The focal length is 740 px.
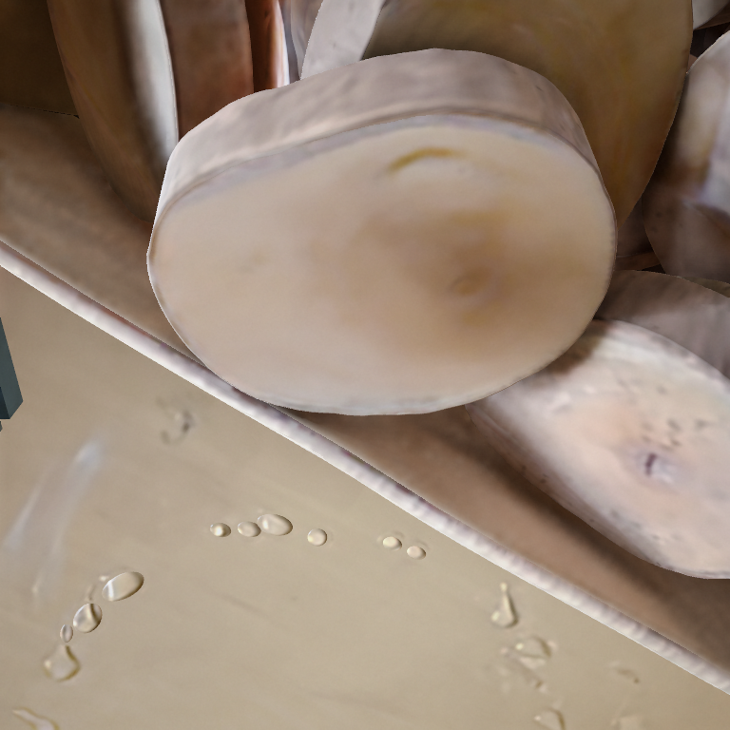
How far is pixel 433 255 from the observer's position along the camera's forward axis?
0.110m

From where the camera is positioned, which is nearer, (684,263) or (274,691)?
(684,263)

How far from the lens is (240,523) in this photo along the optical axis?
8.74 inches

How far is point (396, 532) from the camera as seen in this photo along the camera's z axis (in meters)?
0.223

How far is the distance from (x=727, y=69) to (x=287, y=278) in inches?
3.53

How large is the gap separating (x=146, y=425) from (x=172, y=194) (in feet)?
0.408

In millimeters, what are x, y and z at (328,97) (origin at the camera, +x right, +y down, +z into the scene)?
(-5, -37, 101)

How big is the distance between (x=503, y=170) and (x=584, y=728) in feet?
0.692

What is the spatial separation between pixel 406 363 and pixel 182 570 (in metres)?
0.135

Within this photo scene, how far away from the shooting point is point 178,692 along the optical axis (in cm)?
23.8

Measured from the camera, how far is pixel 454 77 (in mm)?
99

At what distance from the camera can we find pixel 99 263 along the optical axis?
14.4 cm

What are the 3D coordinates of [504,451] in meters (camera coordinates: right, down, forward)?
(0.032, 0.020, 0.169)

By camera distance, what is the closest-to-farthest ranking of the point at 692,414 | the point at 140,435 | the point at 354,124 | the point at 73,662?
the point at 354,124, the point at 692,414, the point at 140,435, the point at 73,662

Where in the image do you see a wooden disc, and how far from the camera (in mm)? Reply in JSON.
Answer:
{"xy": [354, 233], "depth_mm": 106}

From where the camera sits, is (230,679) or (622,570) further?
(230,679)

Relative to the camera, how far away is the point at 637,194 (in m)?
0.147

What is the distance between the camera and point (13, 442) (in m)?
0.215
